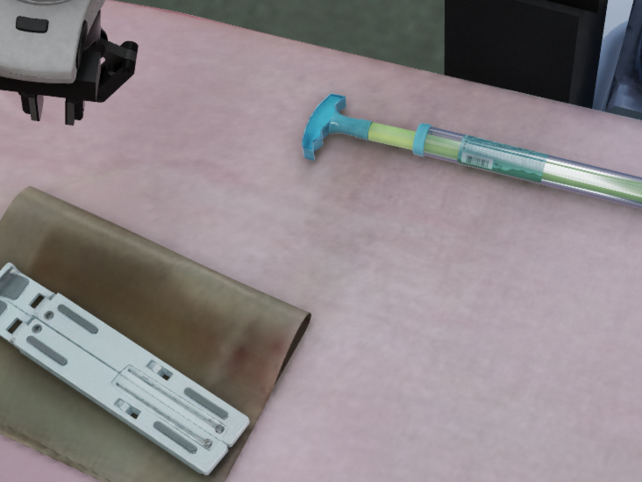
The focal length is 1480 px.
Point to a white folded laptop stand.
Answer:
(173, 406)

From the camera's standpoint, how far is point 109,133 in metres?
1.419

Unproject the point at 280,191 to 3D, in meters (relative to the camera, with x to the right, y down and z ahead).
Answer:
(-0.038, -0.045, 1.369)

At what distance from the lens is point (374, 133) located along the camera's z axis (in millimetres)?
1376

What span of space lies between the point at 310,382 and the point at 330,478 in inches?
3.55

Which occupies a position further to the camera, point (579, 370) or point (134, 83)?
point (134, 83)

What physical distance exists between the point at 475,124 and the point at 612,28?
0.579 m

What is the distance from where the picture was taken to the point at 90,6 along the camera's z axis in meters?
1.008

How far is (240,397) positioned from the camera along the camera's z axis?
125.2 cm

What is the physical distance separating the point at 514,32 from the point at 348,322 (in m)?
0.403

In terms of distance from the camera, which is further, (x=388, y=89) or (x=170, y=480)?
(x=388, y=89)

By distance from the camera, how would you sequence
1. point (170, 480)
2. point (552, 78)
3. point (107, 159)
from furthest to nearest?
point (552, 78), point (107, 159), point (170, 480)

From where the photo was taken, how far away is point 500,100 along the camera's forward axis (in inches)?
55.45

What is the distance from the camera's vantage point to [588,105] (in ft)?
5.765

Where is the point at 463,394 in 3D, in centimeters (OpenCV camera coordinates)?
(12.0, 13.0, 124.6)

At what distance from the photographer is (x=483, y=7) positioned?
1.505 metres

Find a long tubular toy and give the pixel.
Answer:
(320, 125)

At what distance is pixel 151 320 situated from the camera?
1291 millimetres

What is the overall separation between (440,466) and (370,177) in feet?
0.970
